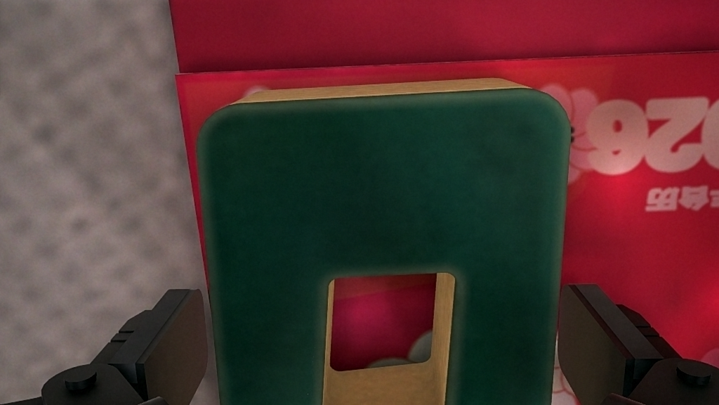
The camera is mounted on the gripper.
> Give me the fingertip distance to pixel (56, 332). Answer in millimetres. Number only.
94
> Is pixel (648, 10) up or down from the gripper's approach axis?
up
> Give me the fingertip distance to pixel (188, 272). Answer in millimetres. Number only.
55
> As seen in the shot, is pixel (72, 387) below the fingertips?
yes
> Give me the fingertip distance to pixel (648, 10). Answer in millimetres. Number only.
95
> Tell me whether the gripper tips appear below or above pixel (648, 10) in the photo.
below
